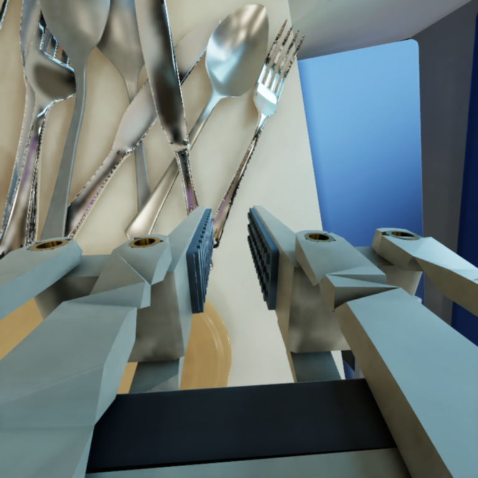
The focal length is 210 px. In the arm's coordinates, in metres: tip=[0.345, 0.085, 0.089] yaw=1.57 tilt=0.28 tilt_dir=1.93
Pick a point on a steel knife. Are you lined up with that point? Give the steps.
Steel knife: pixel (159, 71)
Going straight down, the gripper lands at: (202, 208)
Offset right in the image: about -0.026 m
Offset up in the image: about 0.090 m
Image right, in the arm's axes = (cos(yaw), sin(yaw)) = (cos(1.57), sin(1.57)) = (0.001, 1.000)
Image up, in the arm's axes = (-sin(yaw), cos(yaw)) = (-1.000, 0.001)
Move = offset right * image right + offset up * image up = -0.026 * (0.001, 1.000) + 0.090 * (-1.000, 0.001) = (-0.090, -0.026) m
Goal = tip + move = (0.345, 0.085) + (-0.090, -0.026) = (0.255, 0.059) m
Distance to move = sqrt((-0.090)^2 + (-0.026)^2) = 0.094 m
Lined up (within 0.02 m)? 0.094 >= 0.02, so no
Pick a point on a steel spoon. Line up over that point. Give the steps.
Steel spoon: pixel (228, 45)
Going straight down, the gripper lands at: (202, 208)
Offset right in the image: about 0.028 m
Offset up in the image: about 0.125 m
Image right, in the arm's axes = (cos(yaw), sin(yaw)) = (cos(1.57), sin(1.57)) = (0.001, 1.000)
Image up, in the arm's axes = (-sin(yaw), cos(yaw)) = (-1.000, 0.001)
Move = offset right * image right + offset up * image up = 0.028 * (0.001, 1.000) + 0.125 * (-1.000, 0.001) = (-0.125, 0.028) m
Goal = tip + move = (0.345, 0.085) + (-0.125, 0.028) = (0.220, 0.113) m
Distance to move = sqrt((-0.125)^2 + 0.028^2) = 0.128 m
Lined up to begin with (within 0.02 m)? 0.128 >= 0.02, so no
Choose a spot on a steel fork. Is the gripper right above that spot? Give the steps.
Steel fork: pixel (53, 87)
Going straight down, the gripper lands at: (202, 208)
Offset right in the image: about -0.089 m
Offset up in the image: about 0.080 m
Image right, in the arm's axes = (cos(yaw), sin(yaw)) = (cos(1.57), sin(1.57)) = (0.001, 1.000)
Image up, in the arm's axes = (-sin(yaw), cos(yaw)) = (-1.000, 0.001)
Move = offset right * image right + offset up * image up = -0.089 * (0.001, 1.000) + 0.080 * (-1.000, 0.001) = (-0.080, -0.089) m
Goal = tip + move = (0.345, 0.085) + (-0.080, -0.089) = (0.265, -0.004) m
Distance to move = sqrt((-0.080)^2 + (-0.089)^2) = 0.120 m
Lined up (within 0.02 m)? 0.120 >= 0.02, so no
